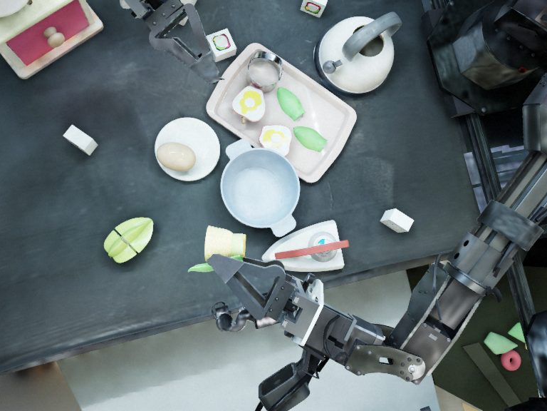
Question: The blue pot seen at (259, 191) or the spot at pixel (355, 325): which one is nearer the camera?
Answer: the spot at pixel (355, 325)

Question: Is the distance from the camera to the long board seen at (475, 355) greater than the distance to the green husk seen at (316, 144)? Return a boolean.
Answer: true

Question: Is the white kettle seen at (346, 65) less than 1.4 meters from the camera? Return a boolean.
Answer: true

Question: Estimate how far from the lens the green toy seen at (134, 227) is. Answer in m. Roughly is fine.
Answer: Depth: 0.64 meters.

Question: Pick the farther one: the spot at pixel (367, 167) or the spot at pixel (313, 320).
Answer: The more distant is the spot at pixel (367, 167).

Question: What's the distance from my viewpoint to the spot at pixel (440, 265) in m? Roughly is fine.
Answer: Estimated at 0.47 meters.

